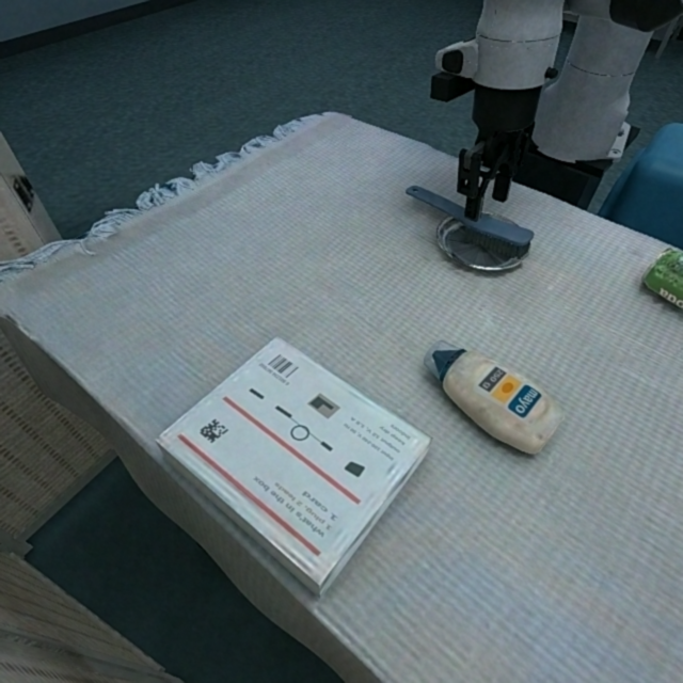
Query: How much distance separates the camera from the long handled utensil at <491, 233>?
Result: 665 millimetres
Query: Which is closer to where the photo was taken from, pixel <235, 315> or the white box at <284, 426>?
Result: the white box at <284, 426>
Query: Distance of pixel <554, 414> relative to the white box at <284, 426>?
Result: 265 millimetres
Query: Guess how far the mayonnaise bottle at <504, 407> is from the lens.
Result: 476 millimetres
